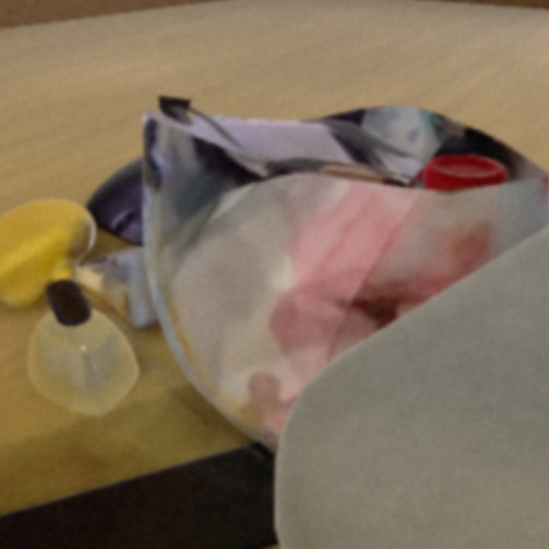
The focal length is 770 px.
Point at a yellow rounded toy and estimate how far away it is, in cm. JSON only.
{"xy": [45, 241], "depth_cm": 63.2}
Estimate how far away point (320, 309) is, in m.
0.35
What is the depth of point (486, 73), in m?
1.44
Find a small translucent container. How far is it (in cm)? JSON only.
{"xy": [92, 352], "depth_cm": 49.0}
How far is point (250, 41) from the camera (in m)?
1.78
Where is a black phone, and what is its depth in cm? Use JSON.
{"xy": [164, 535], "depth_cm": 39.4}
